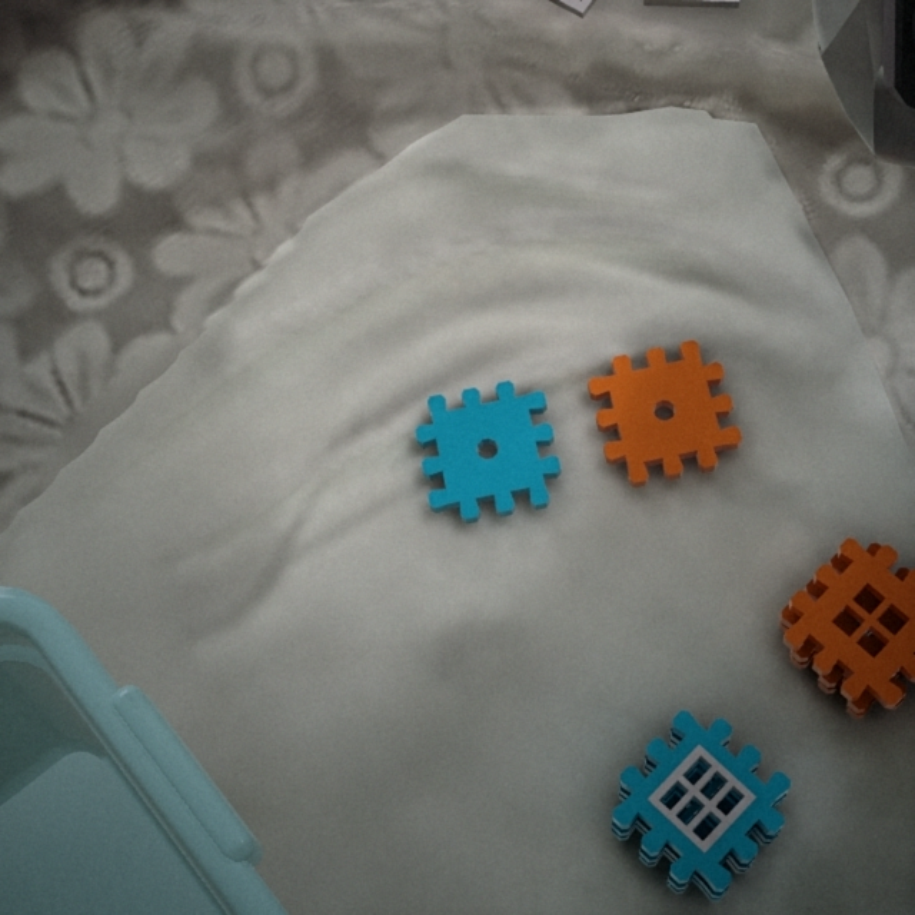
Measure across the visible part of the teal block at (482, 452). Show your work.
Physical size: about 4.8 cm
Edges: (421, 465), (554, 438)
Size in pixels = sqrt((554 - 421)^2 + (465 - 438)^2) = 136 px
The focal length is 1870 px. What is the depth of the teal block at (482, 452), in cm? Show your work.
Distance from the camera = focal length * physical size / size in pixels = 1870 * 4.8 / 136 = 66.0 cm
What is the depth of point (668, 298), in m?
0.684
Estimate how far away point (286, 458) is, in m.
0.673
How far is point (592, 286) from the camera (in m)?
0.687
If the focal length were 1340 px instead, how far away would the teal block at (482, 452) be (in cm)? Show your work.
Distance from the camera = focal length * physical size / size in pixels = 1340 * 4.8 / 136 = 47.3 cm
